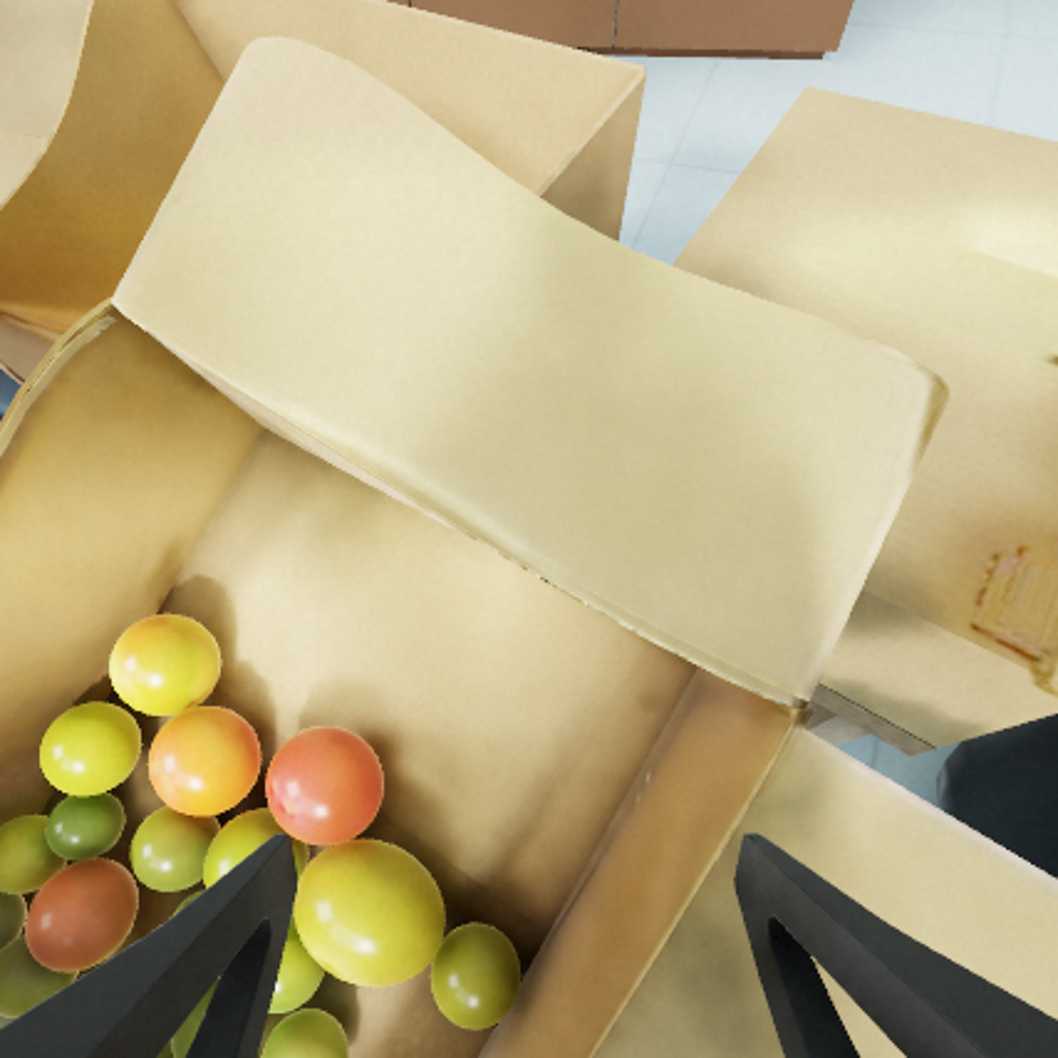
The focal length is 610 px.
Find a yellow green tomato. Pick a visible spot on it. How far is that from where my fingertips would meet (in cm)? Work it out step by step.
Where the fingertips would meet: pixel (516, 857), depth ≈ 12.3 cm
Yellow green tomato: pixel (380, 925), depth ≈ 23.6 cm
Forward = object depth - fingertip depth = 23.6 - 12.3 = 11.3 cm
Right of the fingertips ≈ -4.8 cm
Down from the fingertips ≈ 7.6 cm
Straight-line distance = √(forward² + right² + down²) = √(11.3² + (-4.8)² + 7.6²) = 14.4 cm
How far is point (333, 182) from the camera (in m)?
0.21
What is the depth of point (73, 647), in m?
0.29
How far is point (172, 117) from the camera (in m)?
0.52
